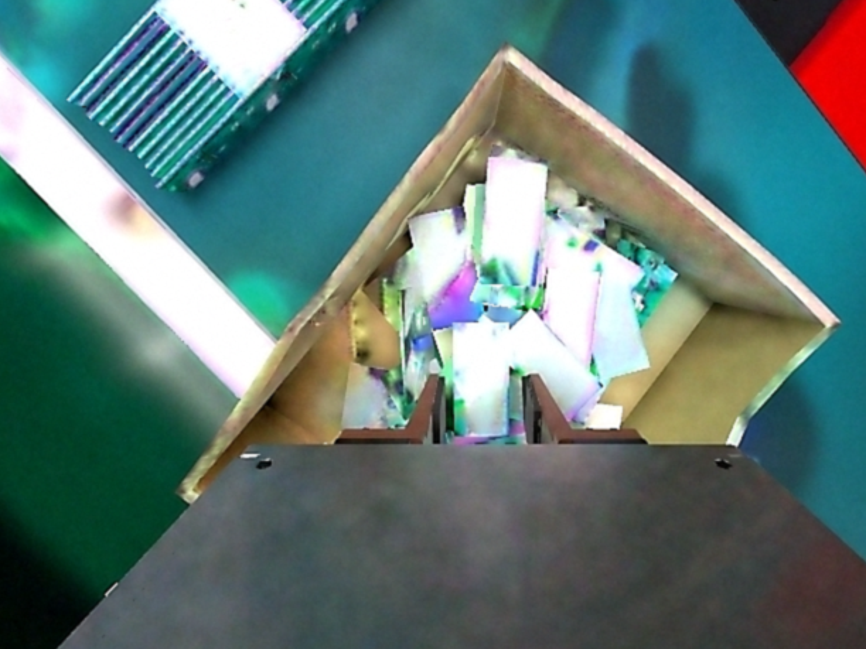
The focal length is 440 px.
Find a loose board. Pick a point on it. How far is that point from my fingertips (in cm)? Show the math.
Where the fingertips would meet: pixel (484, 401), depth ≈ 20.5 cm
Loose board: pixel (490, 373), depth ≈ 21.3 cm
Forward = object depth - fingertip depth = 21.3 - 20.5 = 0.8 cm
Right of the fingertips ≈ 0.3 cm
Down from the fingertips ≈ -1.1 cm
Distance = √(forward² + right² + down²) = √(0.8² + 0.3² + (-1.1)²) = 1.4 cm
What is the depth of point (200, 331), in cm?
25.1
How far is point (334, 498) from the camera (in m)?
0.104
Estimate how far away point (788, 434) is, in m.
0.261
